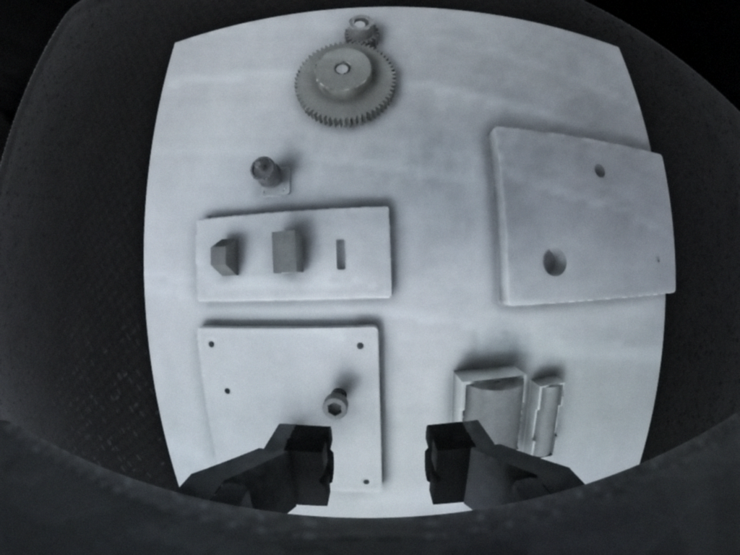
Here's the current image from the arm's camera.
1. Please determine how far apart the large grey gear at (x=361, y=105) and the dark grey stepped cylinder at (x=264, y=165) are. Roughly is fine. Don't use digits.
three inches
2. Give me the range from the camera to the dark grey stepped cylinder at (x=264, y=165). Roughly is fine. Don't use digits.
six inches
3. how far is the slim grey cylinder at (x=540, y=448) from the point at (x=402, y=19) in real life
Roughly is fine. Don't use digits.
twelve inches
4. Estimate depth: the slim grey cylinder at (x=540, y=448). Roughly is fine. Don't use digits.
seven inches
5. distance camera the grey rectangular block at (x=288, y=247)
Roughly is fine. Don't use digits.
six inches
